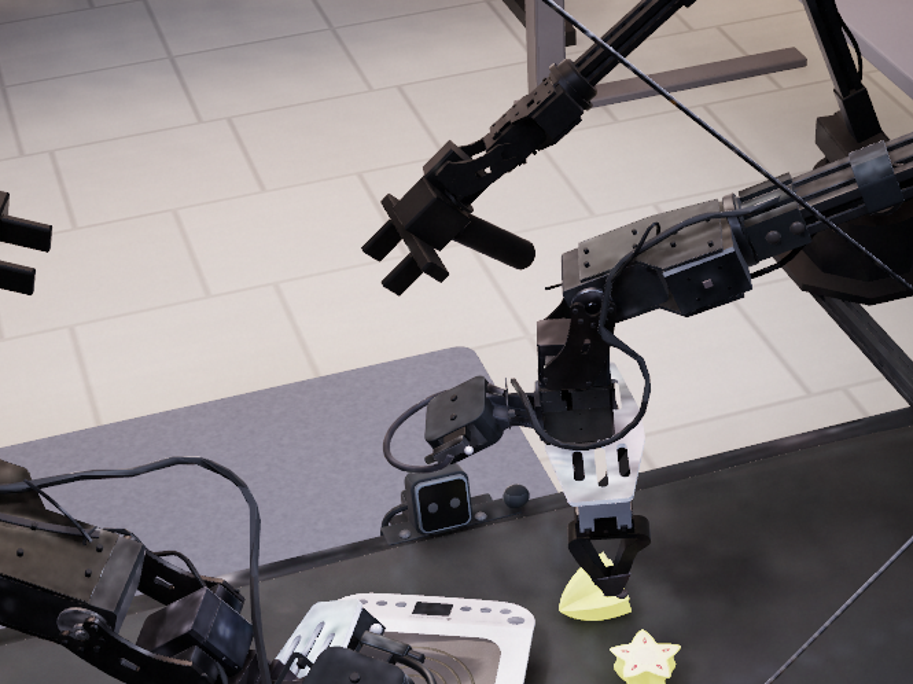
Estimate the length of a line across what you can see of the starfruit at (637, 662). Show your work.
True span ~ 4.5 cm
Opposite edges: (612, 653), (671, 675)
Span in pixels = sqrt((671 - 612)**2 + (675 - 653)**2) = 63 px
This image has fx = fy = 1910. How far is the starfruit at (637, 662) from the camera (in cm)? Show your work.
Distance from the camera = focal length * true span / span in pixels = 1910 * 4.5 / 63 = 136.4 cm
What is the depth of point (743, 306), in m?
3.122
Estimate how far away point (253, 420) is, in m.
2.915
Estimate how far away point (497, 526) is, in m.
1.507
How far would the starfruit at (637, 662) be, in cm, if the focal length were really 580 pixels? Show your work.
Distance from the camera = focal length * true span / span in pixels = 580 * 4.5 / 63 = 41.4 cm
